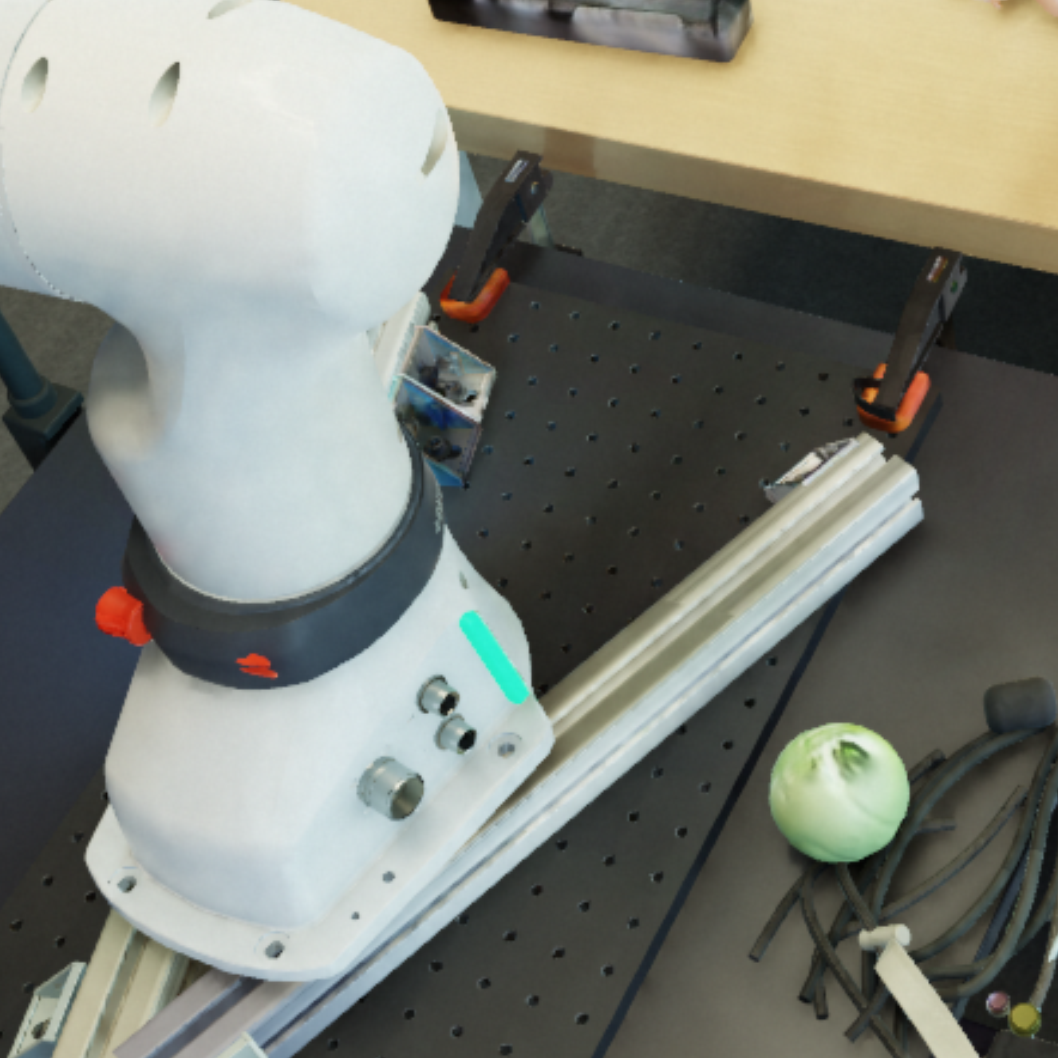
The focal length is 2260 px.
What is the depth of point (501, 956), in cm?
102.2
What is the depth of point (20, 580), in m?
1.203
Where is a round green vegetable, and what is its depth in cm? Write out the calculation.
Position in the image: (836, 800)
Edges: (838, 722), (838, 861)
Span in the image = 861 − 722 = 139 px
Real span ≈ 6.2 cm
Depth = focal length × real span / span in the image = 2260 × 6.2 / 139 = 100.8 cm
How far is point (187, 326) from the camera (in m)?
0.748
